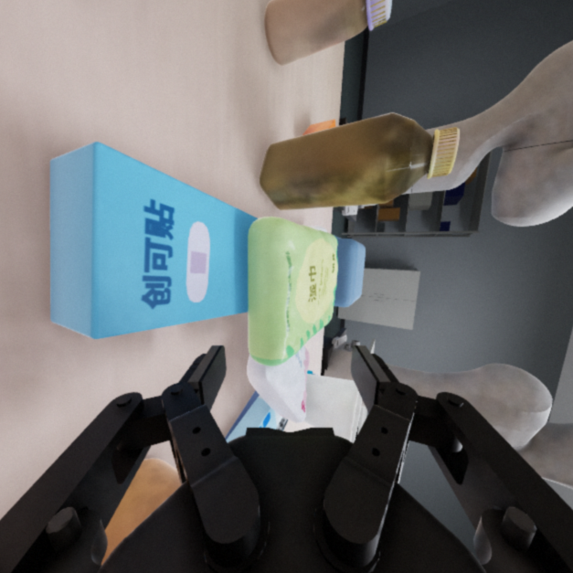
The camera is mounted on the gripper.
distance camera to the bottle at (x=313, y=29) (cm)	19.6
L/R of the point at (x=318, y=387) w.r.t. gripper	right
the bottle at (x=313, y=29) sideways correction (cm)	2.3 right
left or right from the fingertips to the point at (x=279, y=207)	left
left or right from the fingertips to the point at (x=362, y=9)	right
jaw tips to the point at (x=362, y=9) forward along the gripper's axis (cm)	10.9
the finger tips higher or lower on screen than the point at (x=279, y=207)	lower
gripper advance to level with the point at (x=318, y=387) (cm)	9.5
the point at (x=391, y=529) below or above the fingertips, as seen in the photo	below
